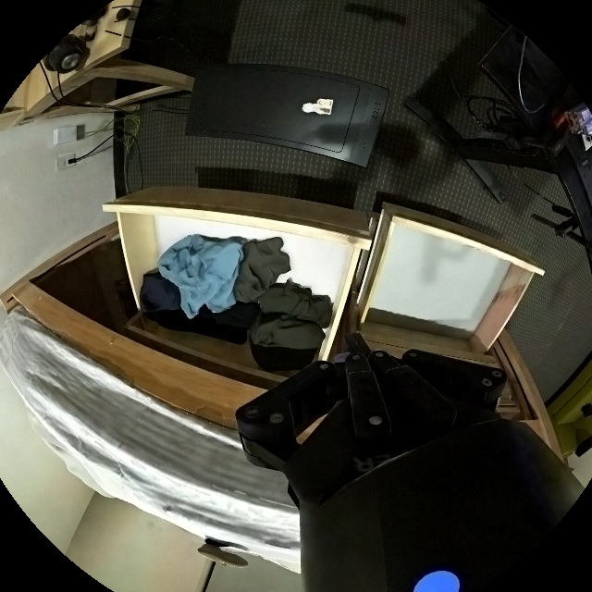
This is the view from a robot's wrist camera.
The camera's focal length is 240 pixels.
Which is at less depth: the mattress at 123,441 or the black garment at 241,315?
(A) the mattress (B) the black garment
(A)

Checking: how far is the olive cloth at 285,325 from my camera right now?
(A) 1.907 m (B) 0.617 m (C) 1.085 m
(B)

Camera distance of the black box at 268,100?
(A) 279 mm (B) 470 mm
(B)

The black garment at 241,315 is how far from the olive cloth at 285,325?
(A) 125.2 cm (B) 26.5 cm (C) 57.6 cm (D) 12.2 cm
(D)

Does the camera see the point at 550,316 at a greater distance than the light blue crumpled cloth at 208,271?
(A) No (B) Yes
(B)

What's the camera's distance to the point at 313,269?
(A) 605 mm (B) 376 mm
(A)

